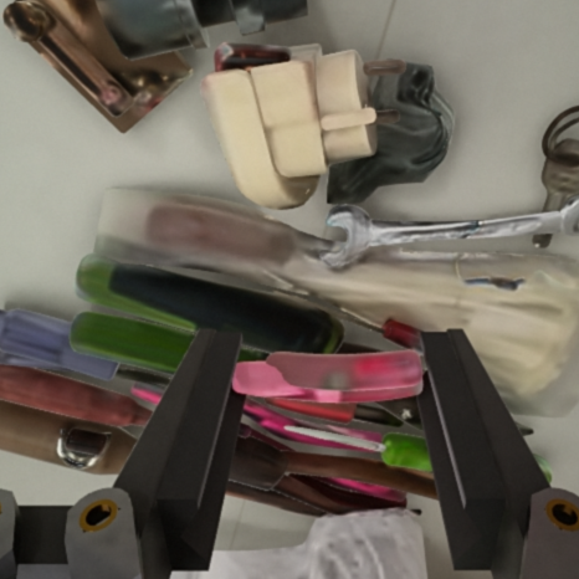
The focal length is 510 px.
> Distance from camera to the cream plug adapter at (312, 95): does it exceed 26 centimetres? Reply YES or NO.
NO
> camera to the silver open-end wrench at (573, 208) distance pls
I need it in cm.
20.4 centimetres
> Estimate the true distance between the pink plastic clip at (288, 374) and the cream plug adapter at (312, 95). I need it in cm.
8.4 centimetres
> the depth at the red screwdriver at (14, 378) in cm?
26.0 centimetres
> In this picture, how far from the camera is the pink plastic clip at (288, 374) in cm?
14.0 centimetres
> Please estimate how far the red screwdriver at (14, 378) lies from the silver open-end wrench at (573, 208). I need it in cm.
26.9 centimetres
